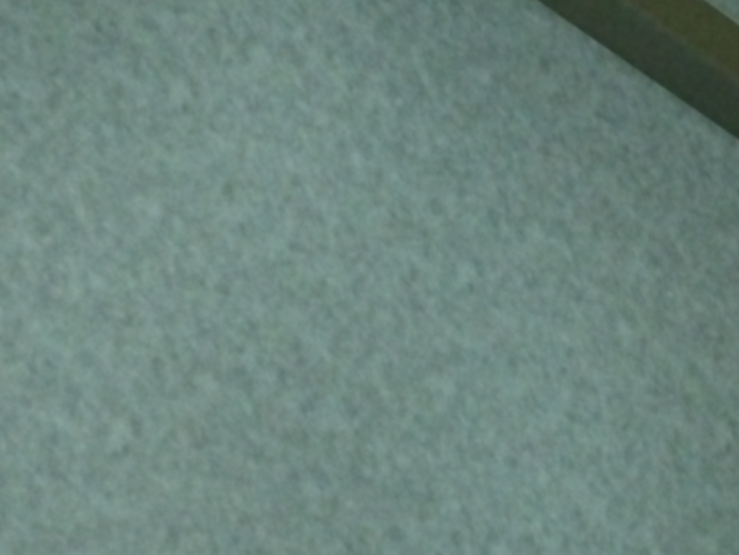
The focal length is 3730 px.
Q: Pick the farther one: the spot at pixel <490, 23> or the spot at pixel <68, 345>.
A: spot at pixel <490, 23>
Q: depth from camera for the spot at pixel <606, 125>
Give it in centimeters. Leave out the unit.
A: 111.7
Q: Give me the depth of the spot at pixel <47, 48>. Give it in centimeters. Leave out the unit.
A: 96.3
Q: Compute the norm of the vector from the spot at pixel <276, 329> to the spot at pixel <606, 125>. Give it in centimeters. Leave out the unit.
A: 17.3
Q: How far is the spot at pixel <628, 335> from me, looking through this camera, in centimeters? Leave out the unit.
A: 108.8
